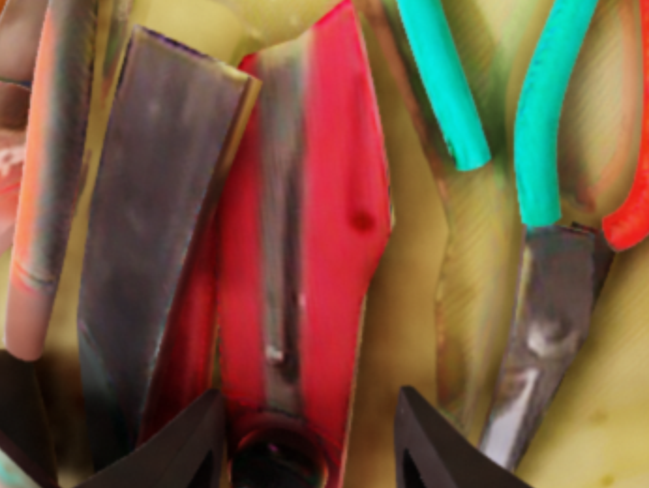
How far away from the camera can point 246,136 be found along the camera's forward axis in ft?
0.308

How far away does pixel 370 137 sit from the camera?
0.292 ft

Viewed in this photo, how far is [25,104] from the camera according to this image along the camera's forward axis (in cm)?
9.8

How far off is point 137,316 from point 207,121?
43 mm

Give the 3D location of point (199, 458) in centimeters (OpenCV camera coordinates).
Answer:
(-2.5, 4.3, 8.5)

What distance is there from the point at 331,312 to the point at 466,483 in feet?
0.155

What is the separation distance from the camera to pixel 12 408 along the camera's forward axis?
111 millimetres

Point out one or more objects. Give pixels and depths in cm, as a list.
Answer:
- red utility knife (274,368): 10.4 cm
- orange pliers (38,151): 8.1 cm
- red green scissors (537,370): 9.7 cm

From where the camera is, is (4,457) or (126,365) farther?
(126,365)

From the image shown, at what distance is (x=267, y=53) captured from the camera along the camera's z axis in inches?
3.52

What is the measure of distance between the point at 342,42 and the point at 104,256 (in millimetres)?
66

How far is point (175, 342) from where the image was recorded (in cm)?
10.4

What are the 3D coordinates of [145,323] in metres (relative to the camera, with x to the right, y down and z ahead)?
(-0.038, 0.017, 0.094)

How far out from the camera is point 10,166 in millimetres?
100

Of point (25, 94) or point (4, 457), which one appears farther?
point (25, 94)

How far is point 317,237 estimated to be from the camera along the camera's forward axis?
95 millimetres

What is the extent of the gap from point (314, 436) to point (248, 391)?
1.9 cm
